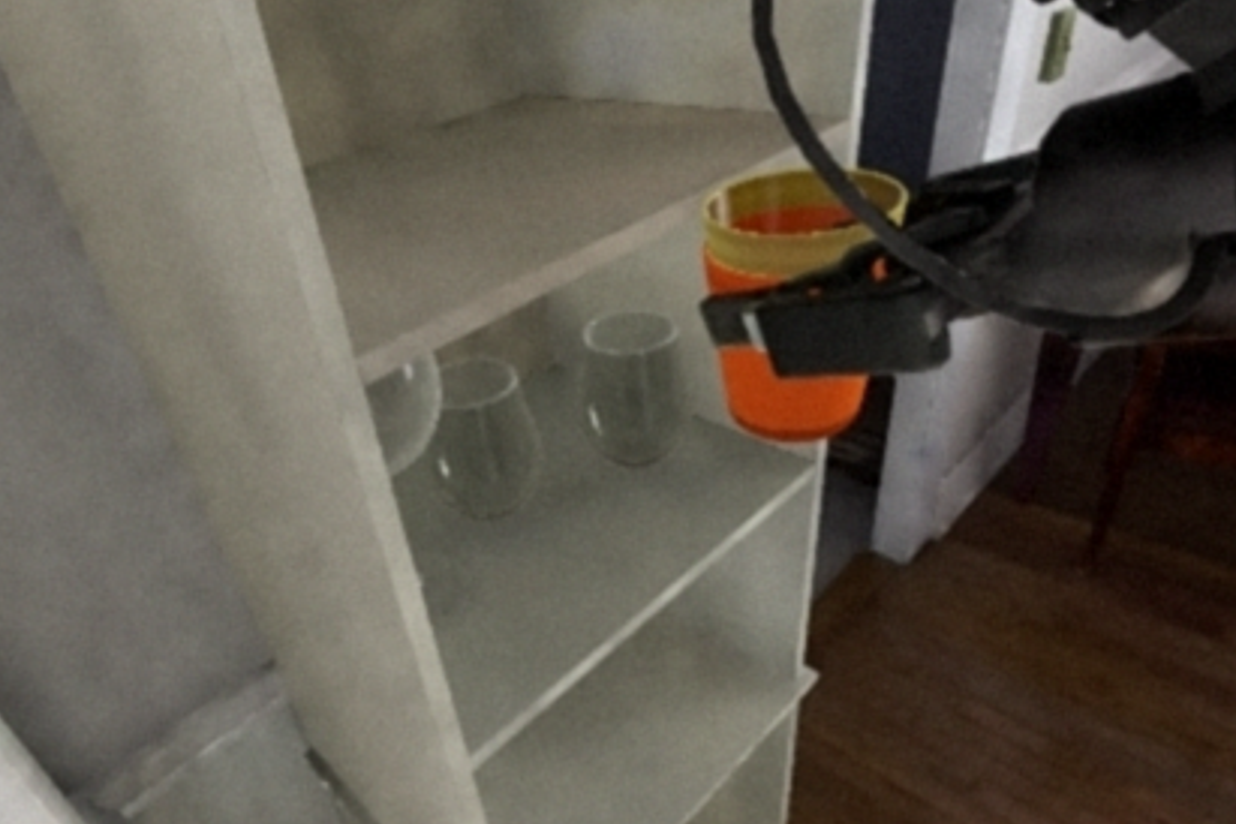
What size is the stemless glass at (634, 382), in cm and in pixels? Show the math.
Actual size ≈ 12.2 cm
Endpoints: (634, 309), (634, 469)
Apparent size = 469 − 309 = 160 px
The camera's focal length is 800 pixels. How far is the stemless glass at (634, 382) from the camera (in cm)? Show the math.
Depth = focal length × actual size / apparent size = 800 × 12.2 / 160 = 61.0 cm
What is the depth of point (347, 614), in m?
0.430
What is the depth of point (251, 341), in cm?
33.3
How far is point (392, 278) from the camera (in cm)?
35.5
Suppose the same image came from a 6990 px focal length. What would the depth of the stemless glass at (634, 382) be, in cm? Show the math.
Depth = focal length × actual size / apparent size = 6990 × 12.2 / 160 = 533.0 cm
